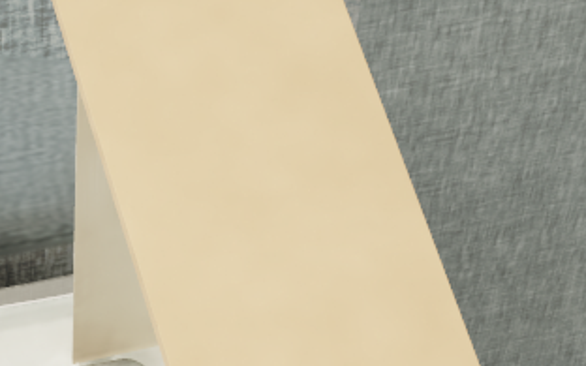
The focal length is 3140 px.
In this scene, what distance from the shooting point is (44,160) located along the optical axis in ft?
5.655

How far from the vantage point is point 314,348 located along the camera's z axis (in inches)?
46.06

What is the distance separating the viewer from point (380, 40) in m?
1.722

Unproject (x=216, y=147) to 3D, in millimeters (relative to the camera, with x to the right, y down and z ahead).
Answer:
(-30, -14, 1219)

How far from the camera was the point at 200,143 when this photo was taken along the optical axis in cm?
122.0

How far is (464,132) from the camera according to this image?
182.2cm

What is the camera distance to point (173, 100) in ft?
4.038

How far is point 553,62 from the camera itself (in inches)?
70.43

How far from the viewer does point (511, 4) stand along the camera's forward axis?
173.0 cm

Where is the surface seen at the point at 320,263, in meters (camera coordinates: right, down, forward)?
(0.010, 0.031, 1.192)

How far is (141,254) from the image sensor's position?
118.8cm
